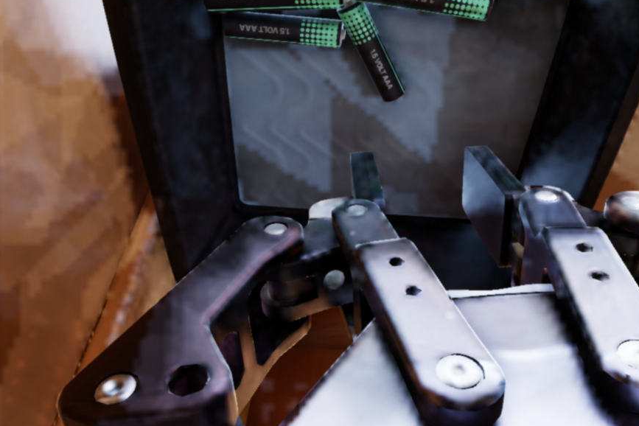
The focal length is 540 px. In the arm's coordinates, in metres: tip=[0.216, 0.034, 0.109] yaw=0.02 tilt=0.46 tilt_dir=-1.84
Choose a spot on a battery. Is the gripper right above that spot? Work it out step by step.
Battery: pixel (365, 26)
Spot straight below the gripper: (415, 40)
Offset right in the picture ~ -0.020 m
Offset up in the picture ~ 0.011 m
Picture right, in the arm's axes = (cos(yaw), sin(yaw)) = (cos(0.02), sin(0.02)) = (1.000, 0.020)
Picture up, in the arm's axes = (-sin(yaw), cos(yaw)) = (-0.020, 1.000)
Move = offset right * picture right + offset up * picture up = -0.020 * (1.000, 0.020) + 0.011 * (-0.020, 1.000) = (-0.020, 0.011) m
New position = tip + move = (0.216, 0.034) + (-0.020, 0.011) = (0.196, 0.045) m
Length of the move = sqrt((-0.020)**2 + 0.011**2) = 0.023 m
Lined up (within 0.02 m)? 0.023 >= 0.02, so no
